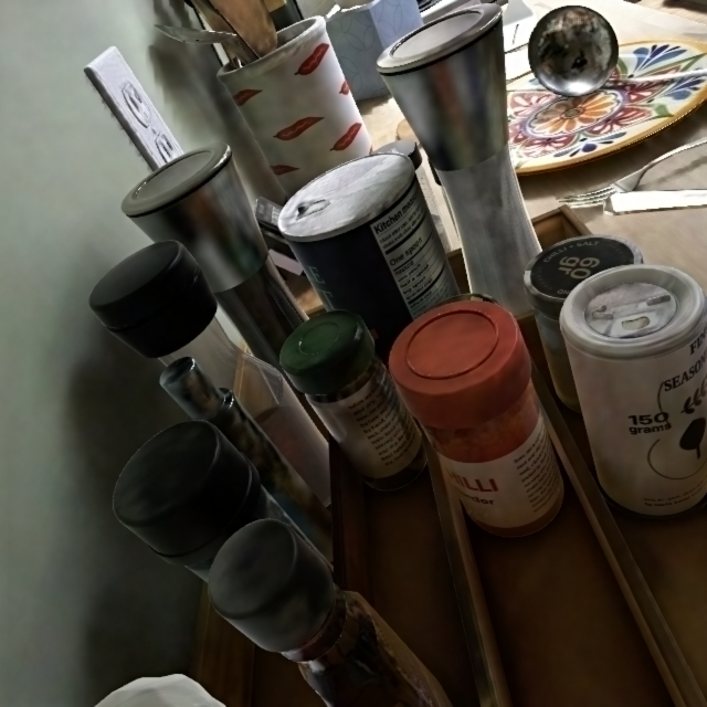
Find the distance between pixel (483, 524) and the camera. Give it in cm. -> 27 centimetres
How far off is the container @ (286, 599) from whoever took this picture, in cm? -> 13 centimetres
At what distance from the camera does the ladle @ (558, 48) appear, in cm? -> 61 centimetres
